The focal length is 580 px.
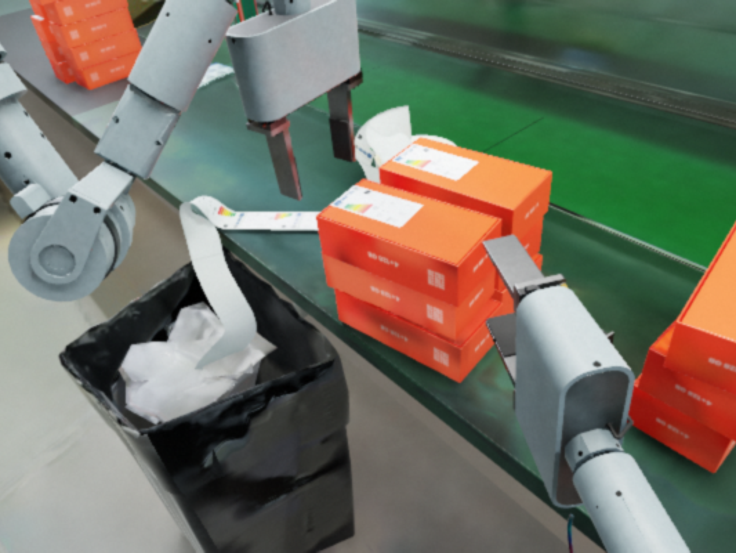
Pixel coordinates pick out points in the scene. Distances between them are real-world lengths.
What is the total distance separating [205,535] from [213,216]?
576 mm

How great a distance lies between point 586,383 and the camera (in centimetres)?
36.9

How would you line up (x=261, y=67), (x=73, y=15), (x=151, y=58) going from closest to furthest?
1. (x=151, y=58)
2. (x=261, y=67)
3. (x=73, y=15)

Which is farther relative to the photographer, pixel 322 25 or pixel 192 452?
pixel 192 452

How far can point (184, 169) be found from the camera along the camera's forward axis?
1126 millimetres

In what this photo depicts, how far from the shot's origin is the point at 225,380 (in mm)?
955

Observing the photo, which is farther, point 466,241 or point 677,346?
point 466,241

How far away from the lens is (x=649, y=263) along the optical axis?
2.601ft

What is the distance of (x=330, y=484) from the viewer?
3.617ft

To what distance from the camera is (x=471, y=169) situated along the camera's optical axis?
69.7 cm

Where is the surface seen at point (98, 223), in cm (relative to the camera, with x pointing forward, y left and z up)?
(39.8, 18.7, 3.7)

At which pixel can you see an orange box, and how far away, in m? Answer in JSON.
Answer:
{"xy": [439, 238], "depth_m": 0.598}

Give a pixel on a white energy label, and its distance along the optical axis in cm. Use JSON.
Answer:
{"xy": [394, 209], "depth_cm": 64.6}

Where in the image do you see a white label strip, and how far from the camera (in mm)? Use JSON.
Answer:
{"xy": [194, 226], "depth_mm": 919}

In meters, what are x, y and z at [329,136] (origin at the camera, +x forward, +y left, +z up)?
(1.181, 0.079, 0.284)

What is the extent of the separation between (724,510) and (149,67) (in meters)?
0.620

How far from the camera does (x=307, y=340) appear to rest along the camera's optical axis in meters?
0.989

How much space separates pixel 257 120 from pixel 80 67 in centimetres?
119.5

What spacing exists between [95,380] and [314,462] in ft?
1.349

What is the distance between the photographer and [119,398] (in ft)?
3.453
